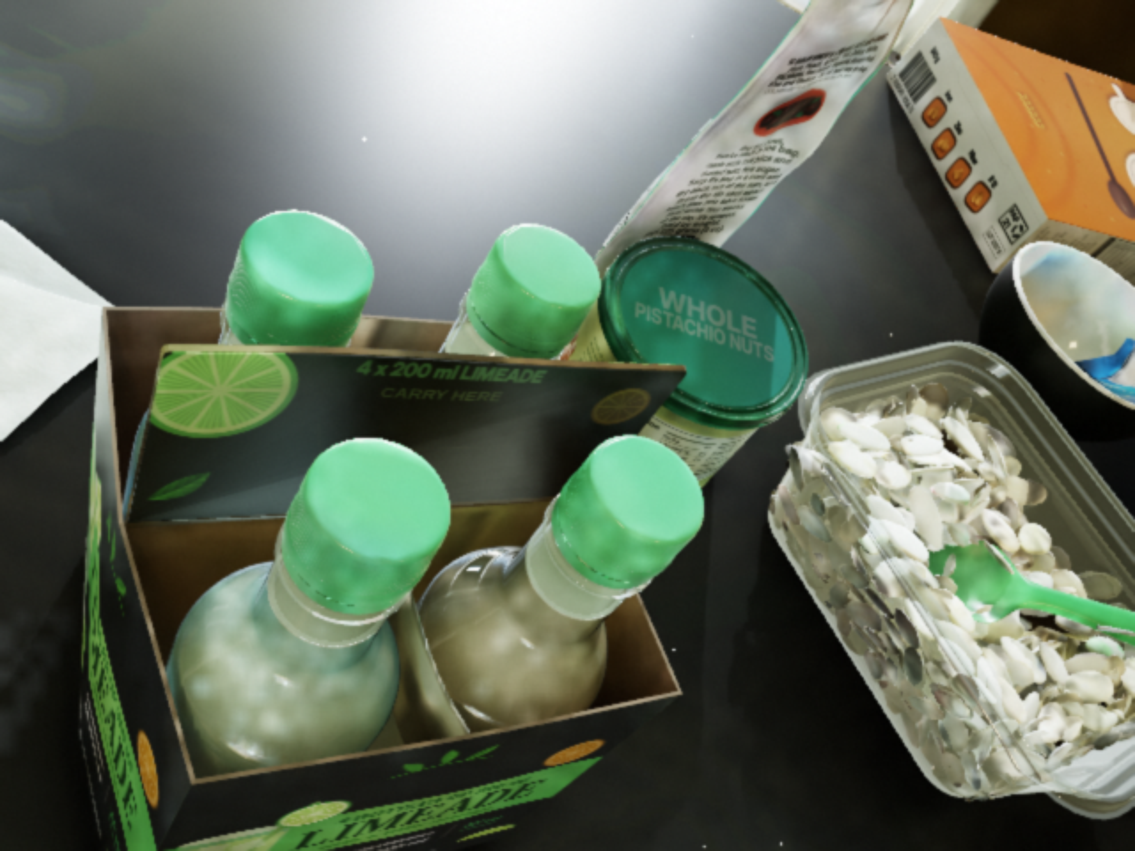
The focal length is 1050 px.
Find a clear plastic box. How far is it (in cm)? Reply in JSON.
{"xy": [848, 516], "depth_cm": 39.6}
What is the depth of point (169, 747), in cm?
19.6
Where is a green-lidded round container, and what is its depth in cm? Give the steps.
Location: (681, 302)
Opposite edges: (623, 251), (784, 412)
Apparent span = √((784 - 623)² + (412 - 251)²) = 228 px
Physical span ≈ 8.7 cm
Distance from the camera = focal length · physical span / apparent span = 1050 · 8.7 / 228 = 40.1 cm
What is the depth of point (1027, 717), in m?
0.394
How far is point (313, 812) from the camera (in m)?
0.226
